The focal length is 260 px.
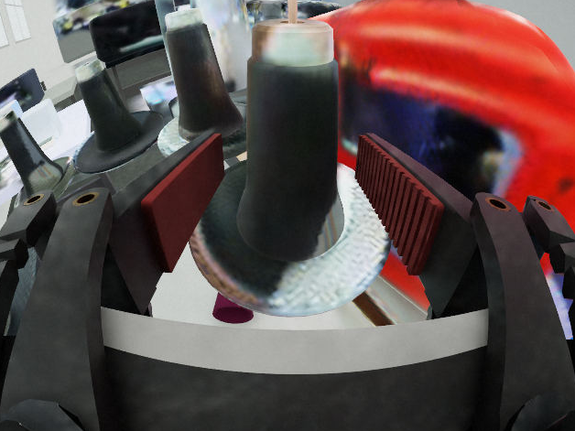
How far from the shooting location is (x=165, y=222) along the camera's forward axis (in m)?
0.058

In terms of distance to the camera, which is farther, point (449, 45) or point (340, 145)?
point (340, 145)

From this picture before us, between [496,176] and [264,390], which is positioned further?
[496,176]

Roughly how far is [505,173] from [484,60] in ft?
0.255

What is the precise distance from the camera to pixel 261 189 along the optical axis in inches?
4.59

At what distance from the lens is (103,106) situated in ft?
0.690

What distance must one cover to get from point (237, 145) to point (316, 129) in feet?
0.425

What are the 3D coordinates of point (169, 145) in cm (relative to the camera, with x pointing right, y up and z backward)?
(-10.5, 6.3, -21.1)

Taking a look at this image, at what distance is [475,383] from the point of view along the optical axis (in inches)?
0.67

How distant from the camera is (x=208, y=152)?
9.2cm

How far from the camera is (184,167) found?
2.76 inches

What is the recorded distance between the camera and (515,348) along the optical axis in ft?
0.050

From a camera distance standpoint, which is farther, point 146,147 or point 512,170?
point 146,147

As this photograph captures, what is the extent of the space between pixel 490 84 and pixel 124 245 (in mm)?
197

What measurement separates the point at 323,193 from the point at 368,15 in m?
0.172

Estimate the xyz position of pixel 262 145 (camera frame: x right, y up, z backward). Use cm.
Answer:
(-1.0, 2.8, -10.0)

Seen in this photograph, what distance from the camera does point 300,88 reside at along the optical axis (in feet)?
0.262
